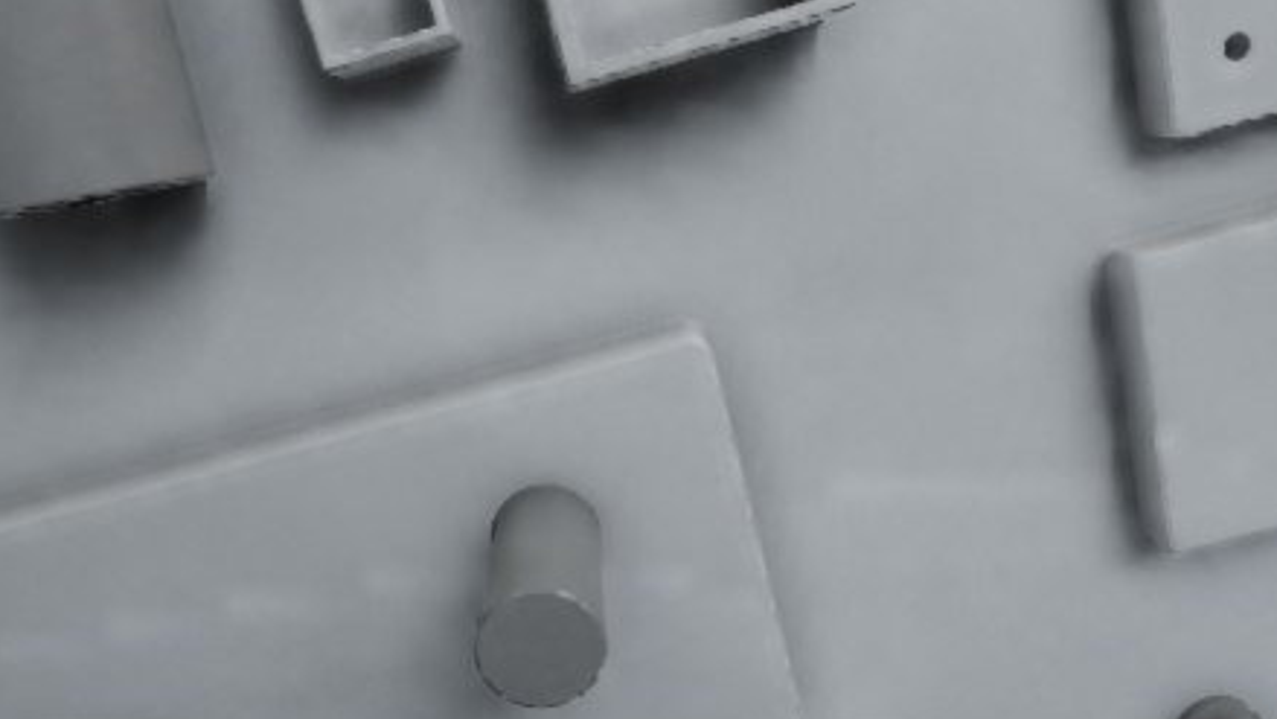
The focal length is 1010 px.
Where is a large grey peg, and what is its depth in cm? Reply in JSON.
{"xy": [527, 659], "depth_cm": 12.1}
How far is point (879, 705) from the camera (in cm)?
17.9
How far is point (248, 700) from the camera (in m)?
0.163
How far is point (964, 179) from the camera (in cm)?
15.5
